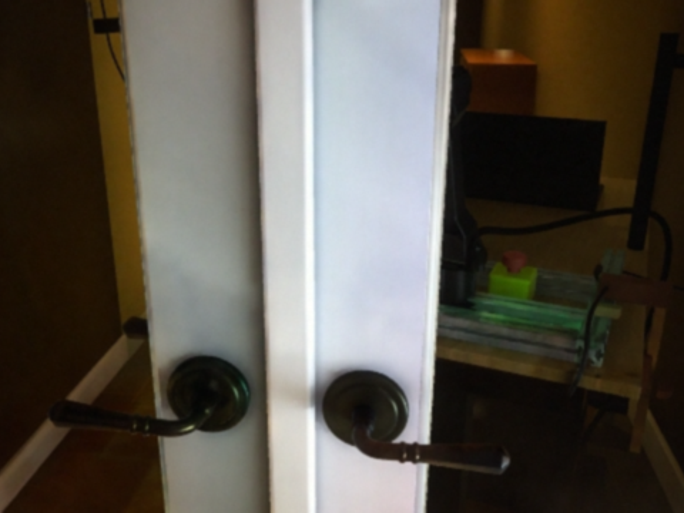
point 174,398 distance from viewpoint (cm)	56.8
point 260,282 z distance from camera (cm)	53.2
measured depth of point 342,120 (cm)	48.1
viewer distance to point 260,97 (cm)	47.2
